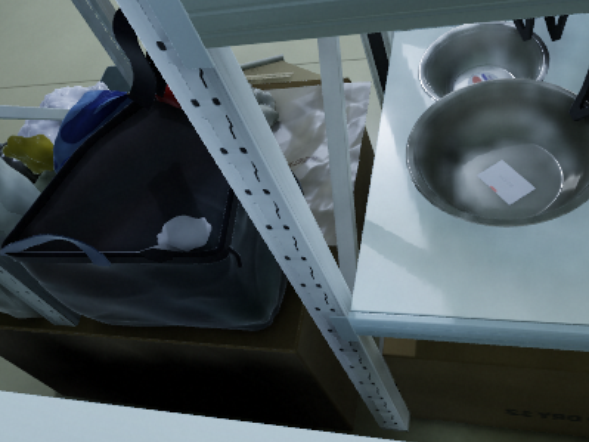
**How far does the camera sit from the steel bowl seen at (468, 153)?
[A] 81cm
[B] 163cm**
[A]

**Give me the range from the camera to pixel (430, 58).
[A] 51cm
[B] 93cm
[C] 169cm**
[B]

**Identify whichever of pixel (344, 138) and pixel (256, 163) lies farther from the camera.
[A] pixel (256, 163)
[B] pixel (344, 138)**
[B]

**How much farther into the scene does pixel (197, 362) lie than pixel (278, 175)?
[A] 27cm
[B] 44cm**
[B]

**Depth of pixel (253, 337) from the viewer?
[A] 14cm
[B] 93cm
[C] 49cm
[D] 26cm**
[B]

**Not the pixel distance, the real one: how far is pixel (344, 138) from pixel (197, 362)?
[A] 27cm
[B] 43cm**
[B]

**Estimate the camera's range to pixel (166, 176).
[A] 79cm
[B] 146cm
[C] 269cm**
[A]

